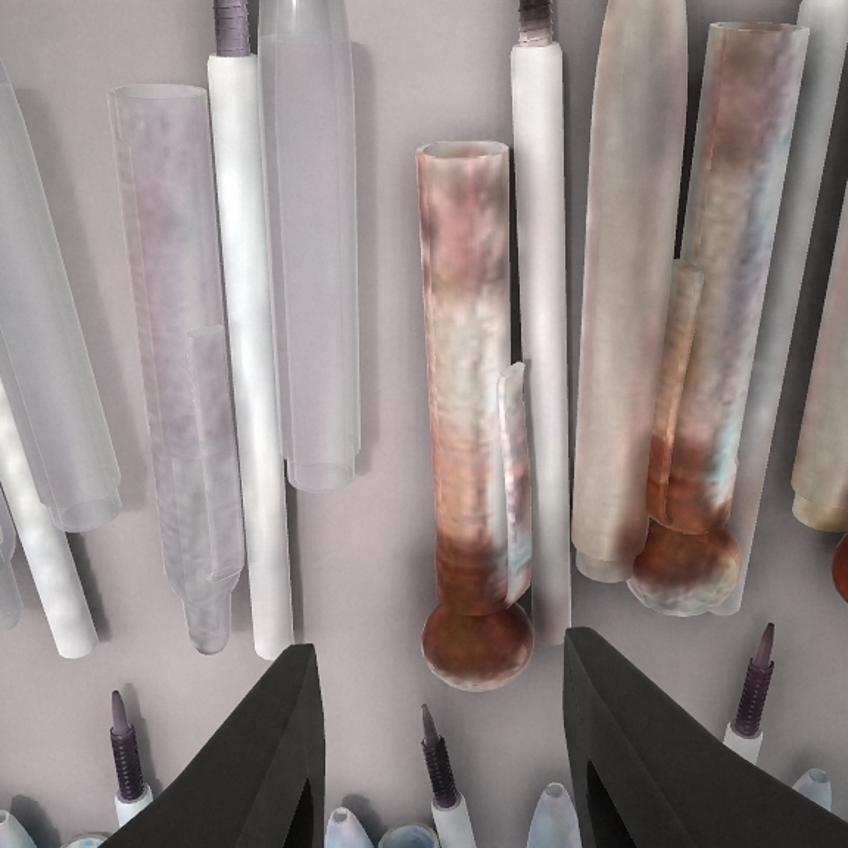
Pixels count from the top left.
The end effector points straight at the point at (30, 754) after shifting 6.8cm to the left and 4.7cm down.
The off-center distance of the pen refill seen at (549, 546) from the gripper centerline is 1.7cm to the right.
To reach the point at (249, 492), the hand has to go left.
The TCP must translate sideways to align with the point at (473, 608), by 0.6cm to the right.
